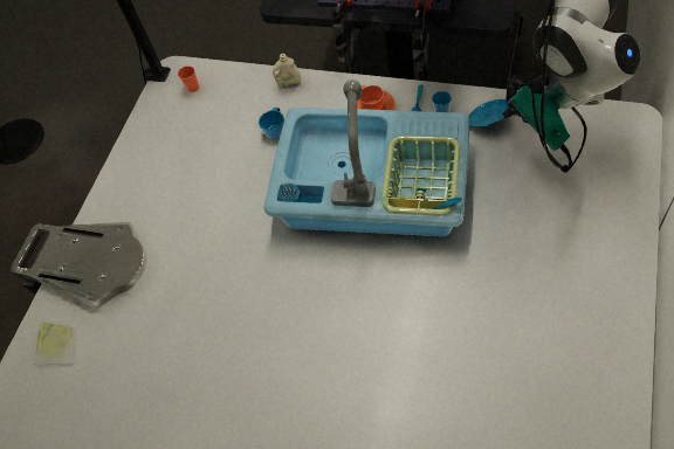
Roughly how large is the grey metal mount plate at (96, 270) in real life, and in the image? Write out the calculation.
Actual span ≈ 29.1 cm
Edge pixels: (10, 266), (147, 264)
Span in the image = √((147 − 10)² + (266 − 264)²) = 137 px
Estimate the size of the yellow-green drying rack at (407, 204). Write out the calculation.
Actual span ≈ 14.3 cm
Edge pixels: (385, 172), (458, 178)
Span in the image = √((458 − 385)² + (178 − 172)²) = 73 px
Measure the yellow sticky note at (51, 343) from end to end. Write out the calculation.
Actual span ≈ 7.1 cm
Edge pixels: (37, 343), (72, 343)
Span in the image = 72 − 37 = 35 px
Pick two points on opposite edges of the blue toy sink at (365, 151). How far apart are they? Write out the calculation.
Actual span ≈ 39.0 cm
Edge pixels: (277, 146), (467, 157)
Span in the image = √((467 − 277)² + (157 − 146)²) = 190 px
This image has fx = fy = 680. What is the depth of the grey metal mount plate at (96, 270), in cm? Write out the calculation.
Distance from the camera = focal length × actual span ÷ span in the image = 680 × 29.1 ÷ 137 = 144.4 cm
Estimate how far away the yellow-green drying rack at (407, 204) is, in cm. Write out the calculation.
Distance from the camera = focal length × actual span ÷ span in the image = 680 × 14.3 ÷ 73 = 133.2 cm
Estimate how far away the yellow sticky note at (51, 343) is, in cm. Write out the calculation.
Distance from the camera = focal length × actual span ÷ span in the image = 680 × 7.1 ÷ 35 = 137.9 cm
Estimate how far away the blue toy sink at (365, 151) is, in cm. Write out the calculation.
Distance from the camera = focal length × actual span ÷ span in the image = 680 × 39.0 ÷ 190 = 139.6 cm
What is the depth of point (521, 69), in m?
2.441
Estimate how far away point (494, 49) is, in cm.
223.6
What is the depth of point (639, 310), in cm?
124.0
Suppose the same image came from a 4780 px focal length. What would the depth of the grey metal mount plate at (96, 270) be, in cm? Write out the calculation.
Distance from the camera = focal length × actual span ÷ span in the image = 4780 × 29.1 ÷ 137 = 1015.3 cm
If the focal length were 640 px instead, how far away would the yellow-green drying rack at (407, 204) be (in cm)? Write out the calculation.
Distance from the camera = focal length × actual span ÷ span in the image = 640 × 14.3 ÷ 73 = 125.4 cm
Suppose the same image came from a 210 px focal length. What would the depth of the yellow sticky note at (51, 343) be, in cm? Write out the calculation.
Distance from the camera = focal length × actual span ÷ span in the image = 210 × 7.1 ÷ 35 = 42.6 cm
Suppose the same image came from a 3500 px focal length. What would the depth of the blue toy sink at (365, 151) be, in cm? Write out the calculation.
Distance from the camera = focal length × actual span ÷ span in the image = 3500 × 39.0 ÷ 190 = 718.4 cm
